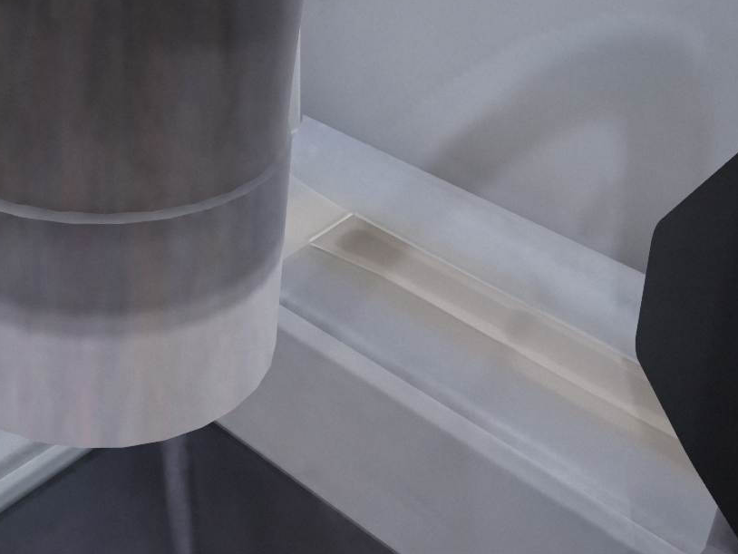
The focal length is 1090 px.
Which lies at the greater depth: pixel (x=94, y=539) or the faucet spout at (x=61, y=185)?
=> Pixel (x=94, y=539) is further away.
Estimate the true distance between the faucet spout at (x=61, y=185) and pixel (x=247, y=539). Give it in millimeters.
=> Around 421 millimeters, point to point.
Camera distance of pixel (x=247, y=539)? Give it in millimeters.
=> Roughly 460 millimeters from the viewpoint.
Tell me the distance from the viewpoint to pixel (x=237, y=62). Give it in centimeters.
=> Estimated at 5.7 centimeters.
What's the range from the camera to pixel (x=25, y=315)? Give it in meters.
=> I'd say 0.061 meters.
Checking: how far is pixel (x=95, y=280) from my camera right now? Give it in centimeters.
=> 5.9 centimeters from the camera.
